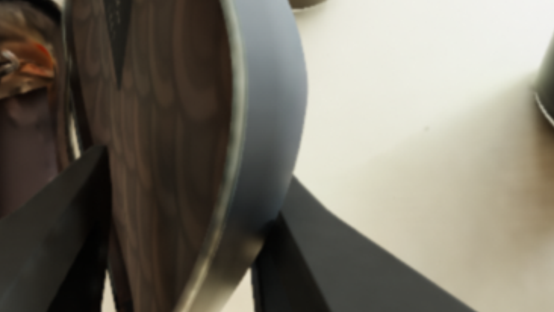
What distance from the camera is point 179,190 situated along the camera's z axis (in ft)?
0.33

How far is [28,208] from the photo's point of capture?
3.02 inches

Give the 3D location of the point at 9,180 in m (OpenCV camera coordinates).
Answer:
(-0.114, 0.011, 0.231)

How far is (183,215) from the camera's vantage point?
0.321 ft

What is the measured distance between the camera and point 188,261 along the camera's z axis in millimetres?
96

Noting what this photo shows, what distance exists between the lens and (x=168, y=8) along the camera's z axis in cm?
9.9

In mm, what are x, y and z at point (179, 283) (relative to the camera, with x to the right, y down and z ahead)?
(-18, 22, 101)

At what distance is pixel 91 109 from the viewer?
0.633ft

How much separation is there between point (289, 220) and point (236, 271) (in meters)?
0.01

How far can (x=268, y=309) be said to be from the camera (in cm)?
10.0

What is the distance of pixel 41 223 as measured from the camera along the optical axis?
0.237 ft

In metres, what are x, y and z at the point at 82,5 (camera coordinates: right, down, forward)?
(-0.077, -0.060, 0.215)

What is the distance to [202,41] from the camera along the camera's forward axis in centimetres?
8.6
